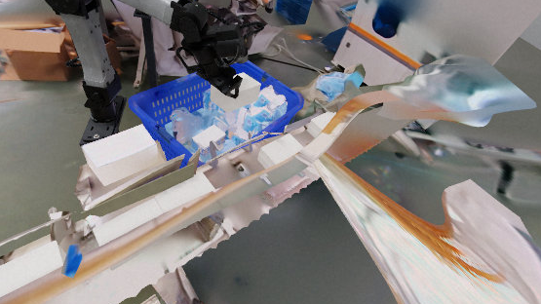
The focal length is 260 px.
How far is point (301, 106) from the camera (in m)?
1.326
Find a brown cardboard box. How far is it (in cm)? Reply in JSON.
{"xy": [43, 55], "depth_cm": 189.2}
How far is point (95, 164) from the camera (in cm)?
59.2
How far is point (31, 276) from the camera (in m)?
0.498
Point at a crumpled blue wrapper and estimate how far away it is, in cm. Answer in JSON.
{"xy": [182, 117], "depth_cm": 127.9}
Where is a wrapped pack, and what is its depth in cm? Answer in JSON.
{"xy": [250, 119], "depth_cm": 136.3}
